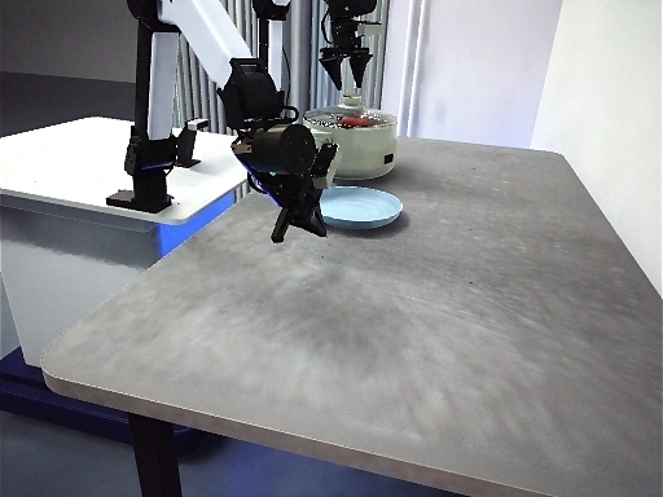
1. Determine whether the spot at (x=601, y=285) is positioned farther from the camera than the clear glass lid at pixel (x=341, y=117).
No
2. Need depth of the blue plate at pixel (x=372, y=205) from the camera. Round it.
40in
3. What distance separates the spot at (x=167, y=34) from the camera? Round it.
29in
4. Report the point-to-point distance between the clear glass lid at pixel (x=341, y=117) and the blue plate at pixel (x=372, y=205). Round it.
10in
